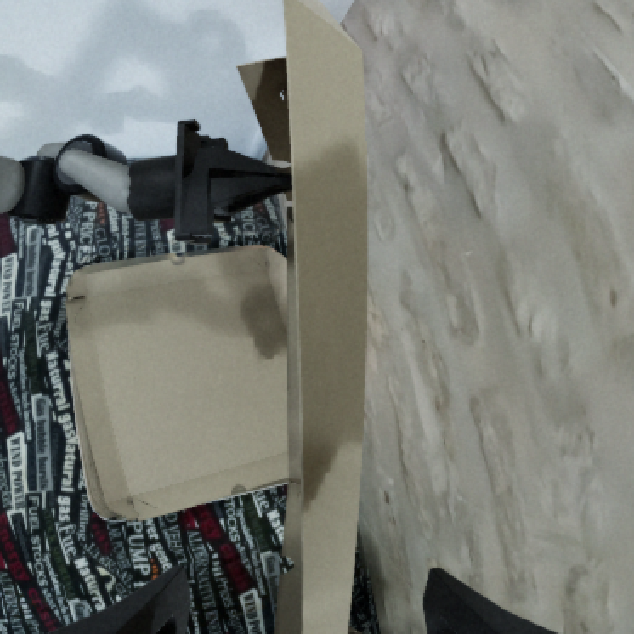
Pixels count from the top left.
Work out whether the spot at column 427, row 143 or the tan cardboard tray at column 143, row 379 is the more distant one.
The tan cardboard tray at column 143, row 379
Tell me whether the spot at column 89, row 439 is closer to the camera than the spot at column 332, row 172. Write 1 for yes and 0 for no.
0
Calculate the distance from the spot at column 89, row 439 to the spot at column 529, row 430. (in cm)
Approximately 58.6 centimetres
I need to know which of the spot at column 0, row 203 and the spot at column 529, row 430 is farther from the camera.
The spot at column 529, row 430
